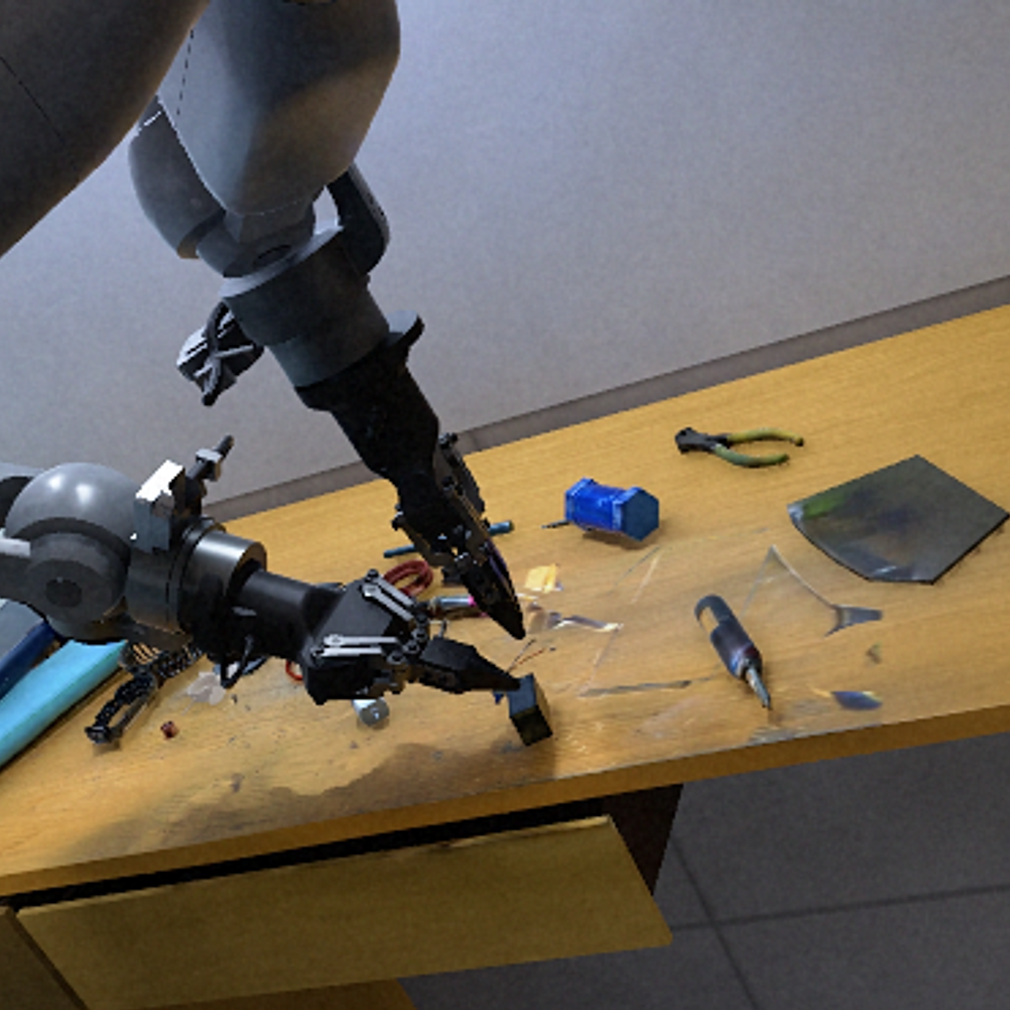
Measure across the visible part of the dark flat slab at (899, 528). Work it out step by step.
True size: about 10.1 cm
Endpoints: (828, 556), (984, 496)
Apparent size = sqrt((984 - 828)^2 + (556 - 496)^2) = 167 px
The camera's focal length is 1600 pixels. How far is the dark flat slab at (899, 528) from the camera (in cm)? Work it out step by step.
Distance from the camera = focal length * true size / apparent size = 1600 * 10.1 / 167 = 96.8 cm
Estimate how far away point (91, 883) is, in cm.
112.9
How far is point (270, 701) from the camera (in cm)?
114.7
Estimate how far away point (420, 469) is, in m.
0.878
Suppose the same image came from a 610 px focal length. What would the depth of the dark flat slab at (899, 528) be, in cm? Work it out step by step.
Distance from the camera = focal length * true size / apparent size = 610 * 10.1 / 167 = 36.9 cm
